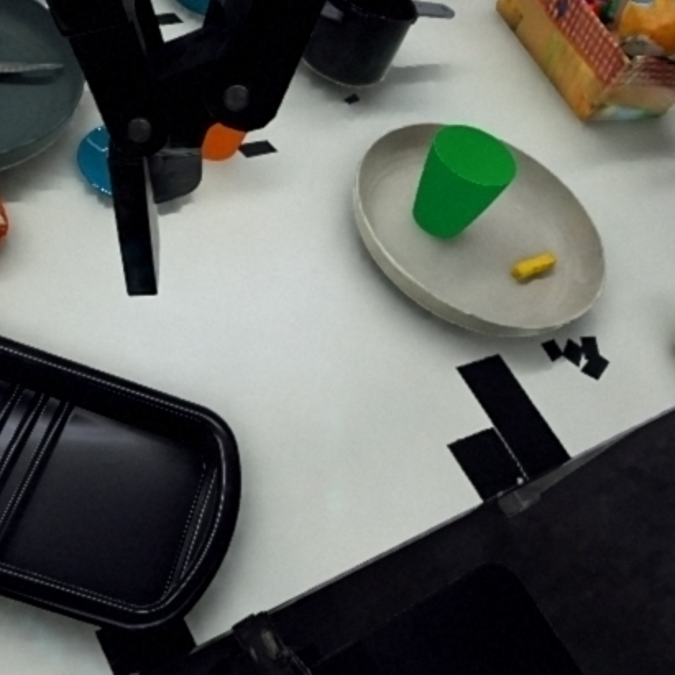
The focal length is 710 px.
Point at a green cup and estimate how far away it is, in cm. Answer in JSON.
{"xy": [480, 160], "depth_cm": 64.9}
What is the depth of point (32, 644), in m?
0.399
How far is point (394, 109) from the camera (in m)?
0.763
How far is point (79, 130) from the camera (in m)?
0.620
